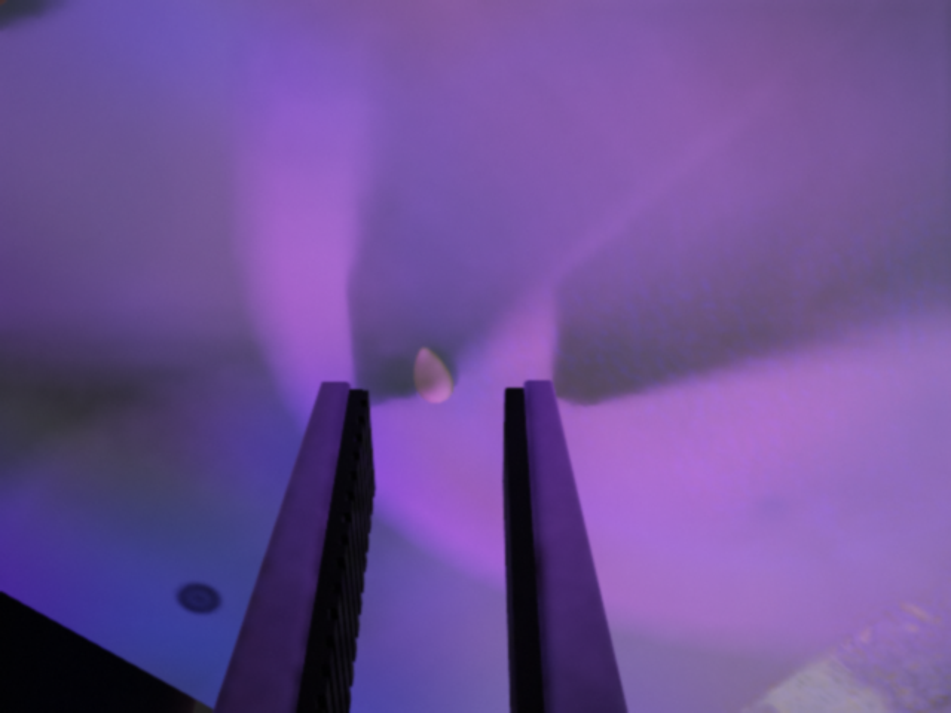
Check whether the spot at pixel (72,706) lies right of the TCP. No
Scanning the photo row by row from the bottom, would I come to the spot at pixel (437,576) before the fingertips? Yes.
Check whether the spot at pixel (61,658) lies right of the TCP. No
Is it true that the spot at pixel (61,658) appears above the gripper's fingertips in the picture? No.
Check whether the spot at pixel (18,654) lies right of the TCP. No
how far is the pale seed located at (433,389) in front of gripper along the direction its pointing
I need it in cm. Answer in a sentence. The forward distance from the fingertips along the gripper's pointing direction to the pale seed located at (433,389) is 1.6 centimeters.
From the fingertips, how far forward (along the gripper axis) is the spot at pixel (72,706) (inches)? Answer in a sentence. The fingertips would draw even with the spot at pixel (72,706) after a forward move of 5.6 inches.
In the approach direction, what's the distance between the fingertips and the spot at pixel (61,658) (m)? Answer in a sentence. Along the gripper's pointing direction, the spot at pixel (61,658) lies ahead of the fingertips by 0.160 meters.
